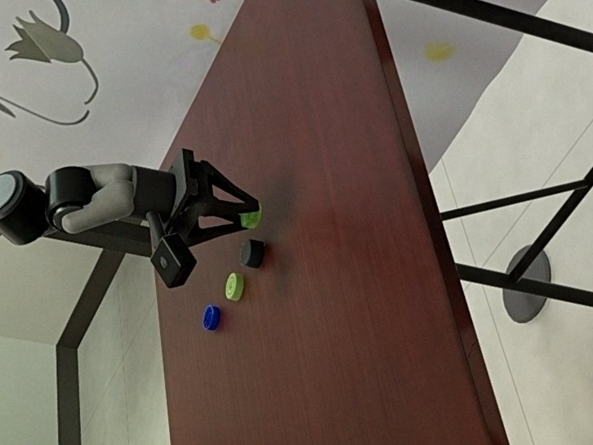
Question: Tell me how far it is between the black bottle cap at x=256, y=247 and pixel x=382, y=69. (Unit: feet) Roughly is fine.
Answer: 1 foot.

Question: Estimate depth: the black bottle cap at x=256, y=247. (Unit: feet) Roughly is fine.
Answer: 5 feet.

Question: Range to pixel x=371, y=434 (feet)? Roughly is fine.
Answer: 4 feet.

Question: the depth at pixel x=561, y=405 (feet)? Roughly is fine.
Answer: 7 feet.

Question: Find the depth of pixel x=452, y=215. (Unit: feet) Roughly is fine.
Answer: 6 feet.

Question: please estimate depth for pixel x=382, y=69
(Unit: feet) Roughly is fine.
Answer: 4 feet.

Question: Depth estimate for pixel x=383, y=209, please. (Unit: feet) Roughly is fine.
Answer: 4 feet.

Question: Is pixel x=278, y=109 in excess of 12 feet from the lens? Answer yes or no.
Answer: No.

